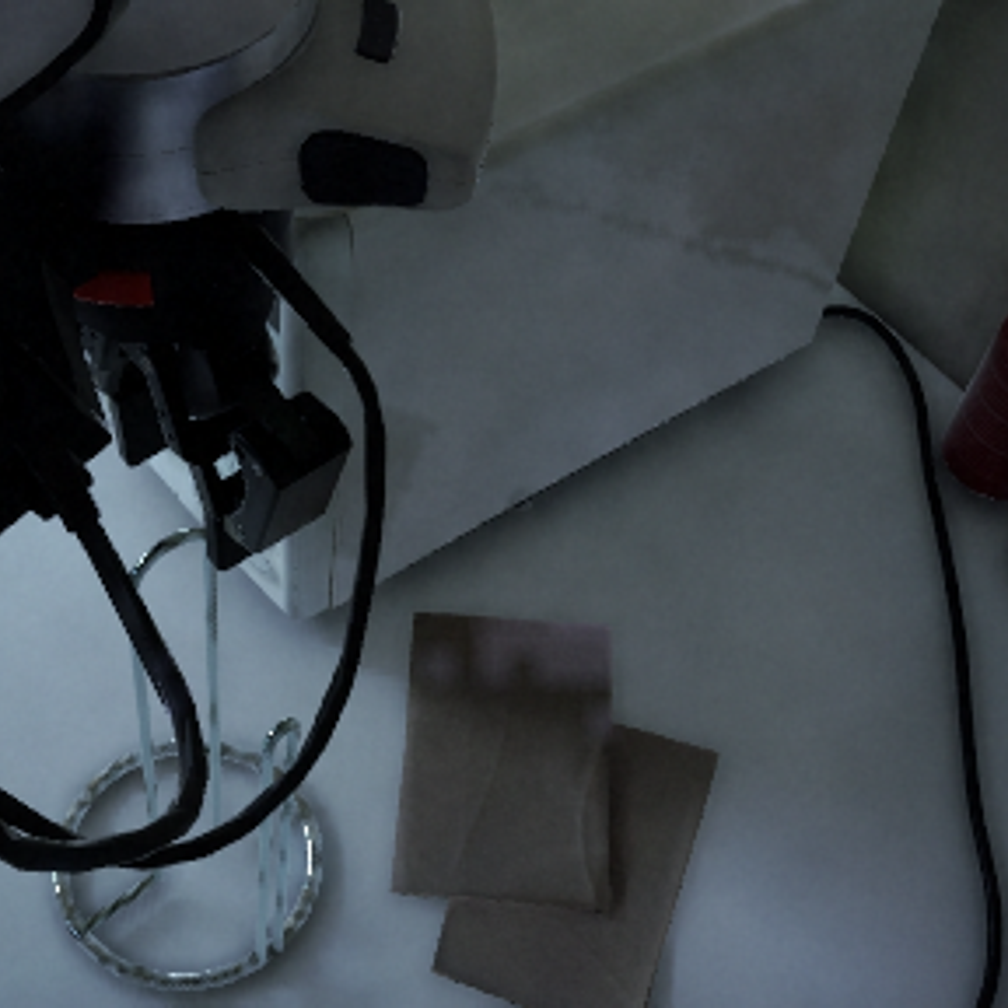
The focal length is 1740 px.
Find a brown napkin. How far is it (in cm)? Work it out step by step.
Position in the image: (519, 778)
Opposite edges: (402, 754), (612, 768)
Apparent span = √((612 - 402)² + (768 - 754)²) = 210 px
True span ≈ 10.9 cm
Distance = focal length · true span / apparent span = 1740 · 10.9 / 210 = 90.3 cm
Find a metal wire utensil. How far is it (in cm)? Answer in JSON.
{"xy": [264, 957], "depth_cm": 81.5}
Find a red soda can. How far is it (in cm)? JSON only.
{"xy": [999, 432], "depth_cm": 97.9}
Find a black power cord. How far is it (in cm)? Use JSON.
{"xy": [985, 869], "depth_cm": 87.9}
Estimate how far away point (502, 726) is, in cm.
90.8
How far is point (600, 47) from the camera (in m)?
0.755
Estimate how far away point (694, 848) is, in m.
0.882
